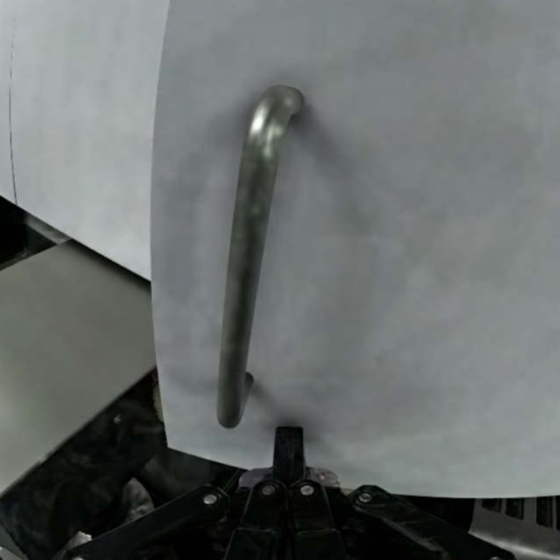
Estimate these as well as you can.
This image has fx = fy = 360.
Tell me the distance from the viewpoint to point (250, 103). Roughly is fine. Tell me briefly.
9 cm, roughly.
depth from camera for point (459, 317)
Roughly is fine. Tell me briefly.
Depth: 11 cm.
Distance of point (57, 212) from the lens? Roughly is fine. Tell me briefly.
36 cm or so.
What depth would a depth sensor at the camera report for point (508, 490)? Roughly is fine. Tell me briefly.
16 cm or so.
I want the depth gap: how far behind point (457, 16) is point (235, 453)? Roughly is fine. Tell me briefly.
Looks like 10 cm.
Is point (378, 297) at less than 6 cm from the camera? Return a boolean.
false
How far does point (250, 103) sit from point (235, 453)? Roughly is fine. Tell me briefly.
Roughly 16 cm.
